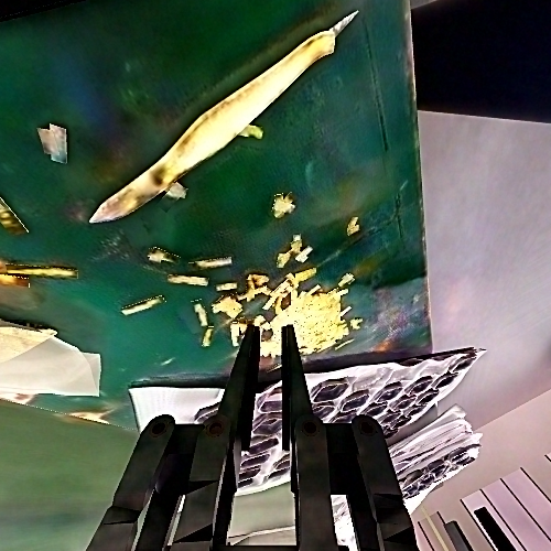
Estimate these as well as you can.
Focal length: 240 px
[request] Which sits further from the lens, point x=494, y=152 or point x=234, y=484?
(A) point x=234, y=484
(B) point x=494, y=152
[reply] B
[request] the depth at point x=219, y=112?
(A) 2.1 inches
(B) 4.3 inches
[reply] B
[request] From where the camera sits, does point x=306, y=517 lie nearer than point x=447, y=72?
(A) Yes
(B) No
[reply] A
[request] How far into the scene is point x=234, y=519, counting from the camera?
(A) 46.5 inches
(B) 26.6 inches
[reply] B
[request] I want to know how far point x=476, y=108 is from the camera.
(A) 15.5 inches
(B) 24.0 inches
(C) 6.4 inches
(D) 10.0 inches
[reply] A
